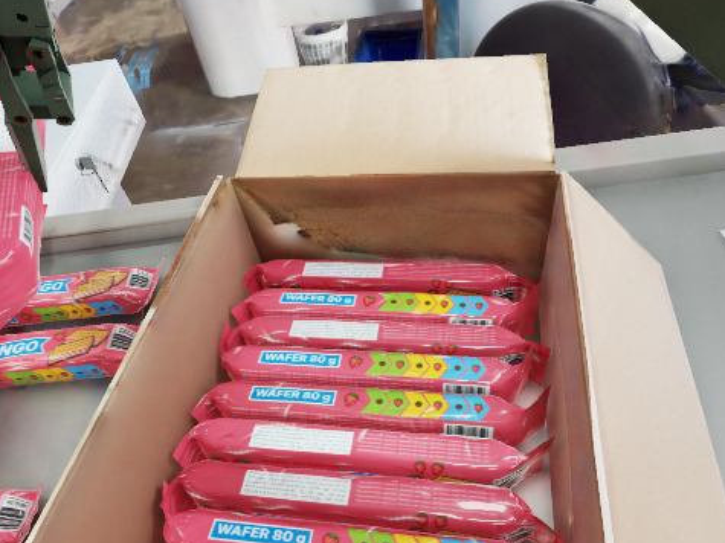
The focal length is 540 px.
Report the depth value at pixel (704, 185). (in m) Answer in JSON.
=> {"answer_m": 0.512}
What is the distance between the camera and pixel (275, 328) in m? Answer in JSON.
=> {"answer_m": 0.401}
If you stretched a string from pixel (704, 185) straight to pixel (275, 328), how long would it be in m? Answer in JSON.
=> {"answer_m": 0.429}
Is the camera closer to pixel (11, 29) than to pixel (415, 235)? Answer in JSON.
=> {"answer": true}
